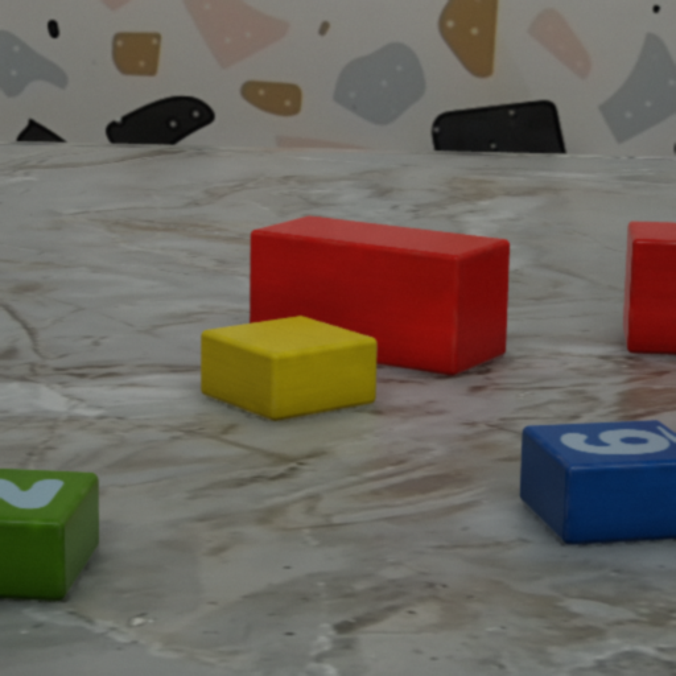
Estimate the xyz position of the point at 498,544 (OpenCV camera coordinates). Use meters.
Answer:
(0.028, 0.037, 0.368)

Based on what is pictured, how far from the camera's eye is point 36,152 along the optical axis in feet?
2.748

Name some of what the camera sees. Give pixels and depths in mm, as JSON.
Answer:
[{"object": "small yellow block", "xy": [342, 363], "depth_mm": 453}, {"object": "blue square block", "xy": [571, 489], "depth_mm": 365}, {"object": "red block", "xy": [415, 292], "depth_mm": 487}]

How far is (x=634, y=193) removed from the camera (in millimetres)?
761

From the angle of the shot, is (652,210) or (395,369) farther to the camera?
(652,210)

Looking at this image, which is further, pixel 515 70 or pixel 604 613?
pixel 515 70

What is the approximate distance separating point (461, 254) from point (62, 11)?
0.446m

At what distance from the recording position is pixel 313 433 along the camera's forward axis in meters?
0.437

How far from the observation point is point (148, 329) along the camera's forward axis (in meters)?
0.530

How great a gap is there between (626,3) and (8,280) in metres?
0.385

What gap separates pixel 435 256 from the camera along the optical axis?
1.583 ft

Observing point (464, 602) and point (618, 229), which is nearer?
point (464, 602)

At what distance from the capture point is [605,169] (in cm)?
81.8

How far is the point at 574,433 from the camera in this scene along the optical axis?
38.4cm

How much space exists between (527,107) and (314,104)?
0.300 feet

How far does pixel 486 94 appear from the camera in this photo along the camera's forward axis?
0.890 m

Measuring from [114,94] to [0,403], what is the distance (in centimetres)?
45.3

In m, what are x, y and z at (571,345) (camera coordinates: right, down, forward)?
(0.059, 0.002, 0.521)
